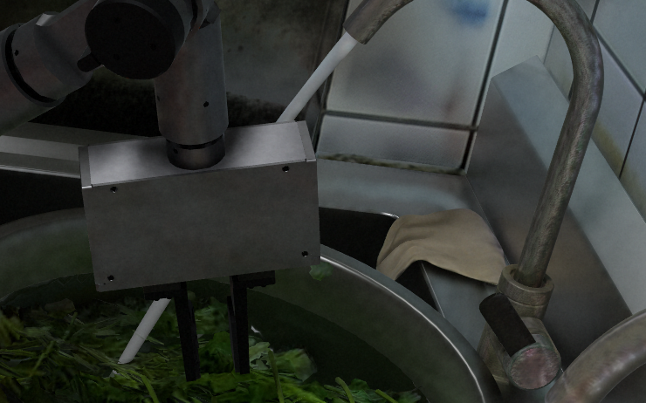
Say the depth of the spot at pixel (4, 378). Answer in m. Digits only.
=> 1.30
Guess how far the faucet handle seen at (496, 303) is from the lens. Answer in m. Digits only.
=> 1.33
How far from the camera would you say the herb sprig seen at (276, 377) is? Answer in m. Digits only.
=> 1.31
Which of the metal faucet spout seen at (562, 160) or the beige cloth seen at (441, 244) is the shorter distance from the camera?
=> metal faucet spout
What is the distance between the camera and the spot at pixel (536, 181)? Answer in m. Digits only.
=> 1.53
